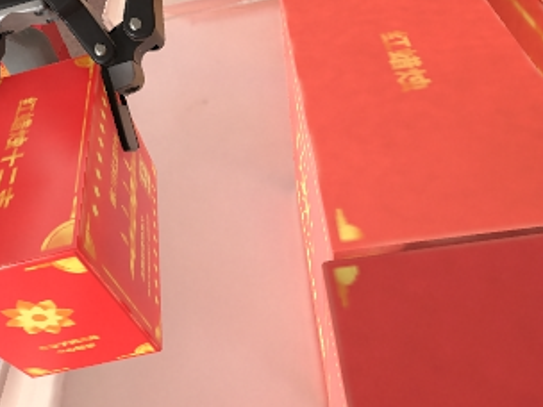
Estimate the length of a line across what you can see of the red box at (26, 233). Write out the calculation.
Physical size ≈ 14.1 cm
Edge pixels: (21, 71), (31, 378)
Size in the image = sqrt((31 - 21)^2 + (378 - 71)^2) = 307 px
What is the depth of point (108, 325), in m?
0.172
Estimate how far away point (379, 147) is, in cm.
11.8
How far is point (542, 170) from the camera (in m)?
0.104
